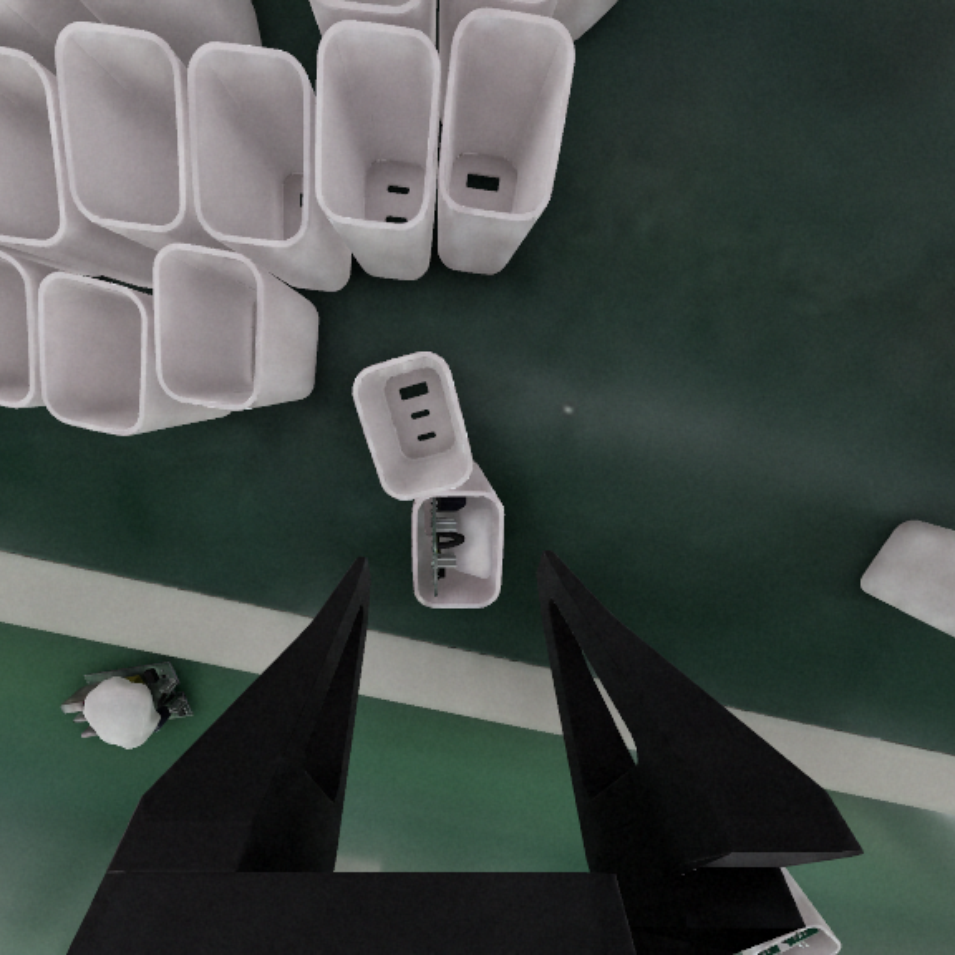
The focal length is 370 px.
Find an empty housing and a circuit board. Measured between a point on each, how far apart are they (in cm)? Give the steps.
Empty housing: at (150, 121), depth ≈ 11.4 cm
Circuit board: at (453, 542), depth ≈ 12.8 cm
Difference in the image plane ≈ 16.3 cm
Depth difference = 12.8 − 11.4 = 1.4 cm
Distance = √(difference in the image plane² + depth difference²) = √(16.3² + 1.4²) = 16.4 cm
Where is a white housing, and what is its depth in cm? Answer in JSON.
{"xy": [438, 470], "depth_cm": 13.8}
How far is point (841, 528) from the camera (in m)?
0.179
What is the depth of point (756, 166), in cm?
14.0
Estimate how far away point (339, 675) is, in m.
0.109
